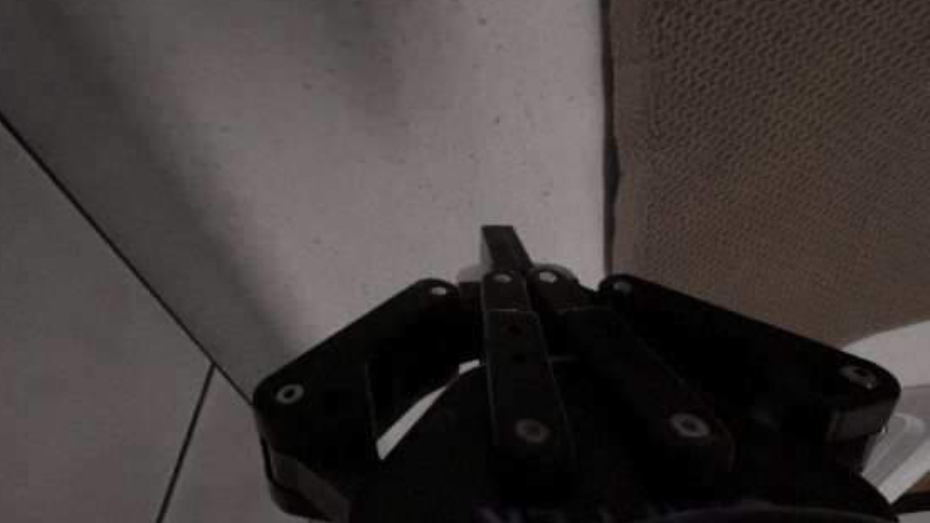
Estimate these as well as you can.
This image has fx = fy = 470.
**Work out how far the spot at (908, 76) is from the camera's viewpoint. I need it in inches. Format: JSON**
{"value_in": 8.3}

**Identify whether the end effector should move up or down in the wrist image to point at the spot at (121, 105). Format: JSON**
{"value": "up"}

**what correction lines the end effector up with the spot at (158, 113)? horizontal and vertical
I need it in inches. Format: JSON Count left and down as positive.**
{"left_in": 5.6, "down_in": -1.6}

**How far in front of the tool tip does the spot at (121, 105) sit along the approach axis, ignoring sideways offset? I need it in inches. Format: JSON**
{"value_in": 2.4}

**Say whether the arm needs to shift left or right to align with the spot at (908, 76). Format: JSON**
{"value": "right"}

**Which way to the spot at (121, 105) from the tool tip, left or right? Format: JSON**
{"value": "left"}

